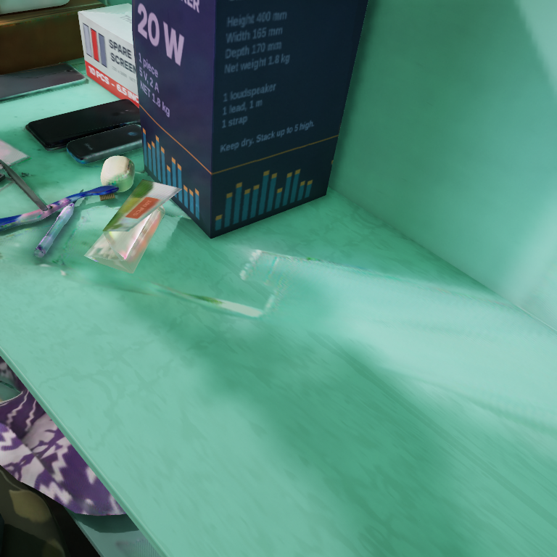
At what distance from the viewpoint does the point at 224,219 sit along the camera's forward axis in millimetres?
669

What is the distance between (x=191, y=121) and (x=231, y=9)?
13.6 centimetres

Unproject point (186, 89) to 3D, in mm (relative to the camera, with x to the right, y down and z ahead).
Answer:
(-98, -199, 585)

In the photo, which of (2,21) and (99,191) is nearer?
(99,191)

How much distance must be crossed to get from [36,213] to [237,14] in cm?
33.2

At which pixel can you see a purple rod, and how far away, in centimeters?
[48, 237], 62.7 centimeters

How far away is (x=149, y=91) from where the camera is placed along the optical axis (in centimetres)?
65.6

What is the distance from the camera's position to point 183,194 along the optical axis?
2.255ft

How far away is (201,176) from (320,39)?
19.5 centimetres

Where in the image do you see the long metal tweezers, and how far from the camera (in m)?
[12, 176], 0.698 m

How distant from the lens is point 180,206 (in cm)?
70.8

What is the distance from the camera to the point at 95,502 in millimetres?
732

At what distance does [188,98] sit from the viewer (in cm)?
58.8

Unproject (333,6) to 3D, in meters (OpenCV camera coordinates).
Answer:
(0.057, -0.280, 0.570)

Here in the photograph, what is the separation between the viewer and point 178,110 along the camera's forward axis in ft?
2.022

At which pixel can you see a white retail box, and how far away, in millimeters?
(105, 62), 879 millimeters

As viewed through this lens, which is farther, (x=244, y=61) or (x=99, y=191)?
(x=99, y=191)

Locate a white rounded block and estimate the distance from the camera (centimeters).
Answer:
[120, 172], 70.8 centimeters

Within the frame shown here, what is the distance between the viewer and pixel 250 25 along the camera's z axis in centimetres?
52.1

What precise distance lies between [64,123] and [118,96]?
128 mm

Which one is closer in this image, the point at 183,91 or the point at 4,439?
the point at 183,91
